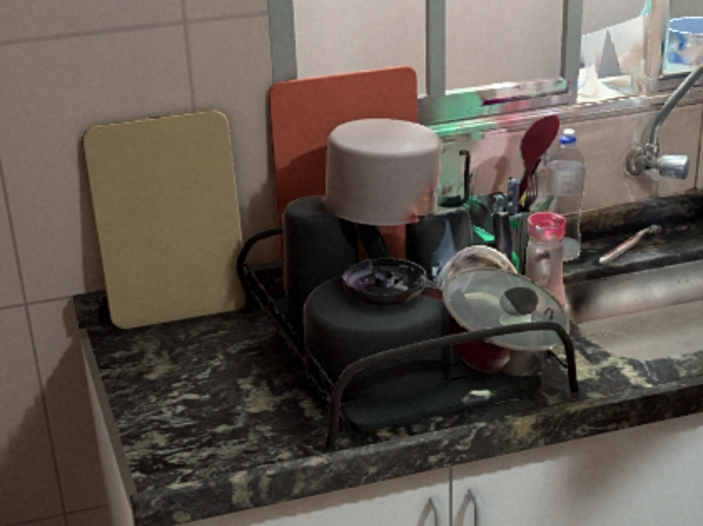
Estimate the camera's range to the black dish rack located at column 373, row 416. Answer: 1.79 metres
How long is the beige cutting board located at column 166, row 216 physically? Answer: 0.33 metres
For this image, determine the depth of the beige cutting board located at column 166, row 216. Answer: 2.03 metres
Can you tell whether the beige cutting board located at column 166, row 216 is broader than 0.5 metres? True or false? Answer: false
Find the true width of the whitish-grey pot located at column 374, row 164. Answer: 0.17 metres
